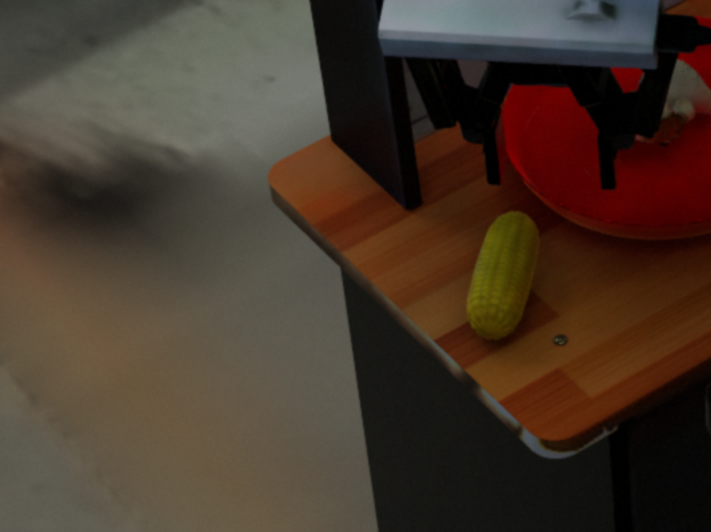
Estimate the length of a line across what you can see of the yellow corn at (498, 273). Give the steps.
Real size ≈ 3.2 cm
Endpoints: (475, 267), (532, 283)
Size in the image = √((532 - 475)² + (283 - 267)²) = 59 px
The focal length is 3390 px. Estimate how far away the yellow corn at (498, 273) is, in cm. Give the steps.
Distance = focal length × real size / size in the image = 3390 × 3.2 / 59 = 183.9 cm
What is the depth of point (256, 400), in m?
2.626
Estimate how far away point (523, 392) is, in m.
1.807
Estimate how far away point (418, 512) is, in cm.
213.4
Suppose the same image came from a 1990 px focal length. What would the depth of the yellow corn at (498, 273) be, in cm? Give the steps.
Distance = focal length × real size / size in the image = 1990 × 3.2 / 59 = 107.9 cm
